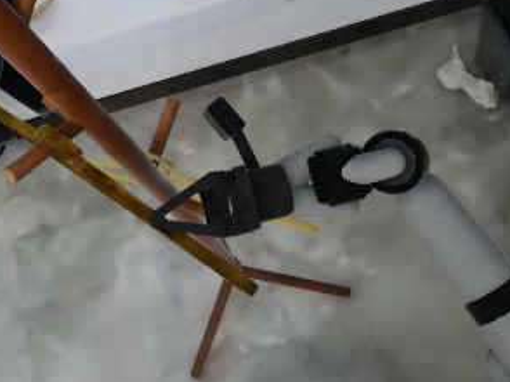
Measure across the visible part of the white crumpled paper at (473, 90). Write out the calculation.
True span ≈ 14.5 cm
Endpoints: (446, 62), (489, 107)
Span in pixels = √((489 − 446)² + (107 − 62)²) = 62 px
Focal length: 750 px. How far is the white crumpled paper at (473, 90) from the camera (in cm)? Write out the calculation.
Distance = focal length × true span / span in pixels = 750 × 14.5 / 62 = 175.4 cm
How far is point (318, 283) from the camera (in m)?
1.657
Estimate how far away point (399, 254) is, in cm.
170.4
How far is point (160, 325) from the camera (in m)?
1.768
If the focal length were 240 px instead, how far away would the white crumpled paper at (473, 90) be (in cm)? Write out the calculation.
Distance = focal length × true span / span in pixels = 240 × 14.5 / 62 = 56.1 cm
